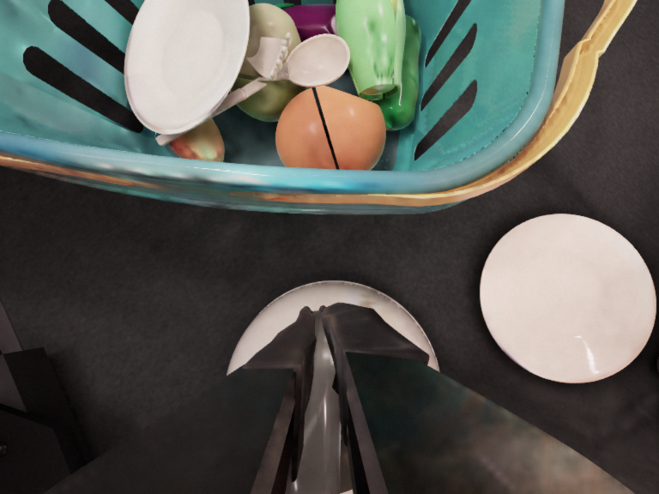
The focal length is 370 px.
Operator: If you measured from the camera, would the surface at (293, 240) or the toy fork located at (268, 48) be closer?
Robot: the toy fork located at (268, 48)
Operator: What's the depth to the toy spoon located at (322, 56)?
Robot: approx. 21.0 centimetres
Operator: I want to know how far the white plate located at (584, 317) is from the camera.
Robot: approx. 22.2 centimetres
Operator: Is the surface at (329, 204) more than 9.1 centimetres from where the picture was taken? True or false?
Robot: true
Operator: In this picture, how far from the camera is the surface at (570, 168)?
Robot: approx. 23.6 centimetres
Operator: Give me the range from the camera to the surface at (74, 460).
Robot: approx. 19.4 centimetres
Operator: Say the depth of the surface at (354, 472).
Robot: approx. 6.0 centimetres
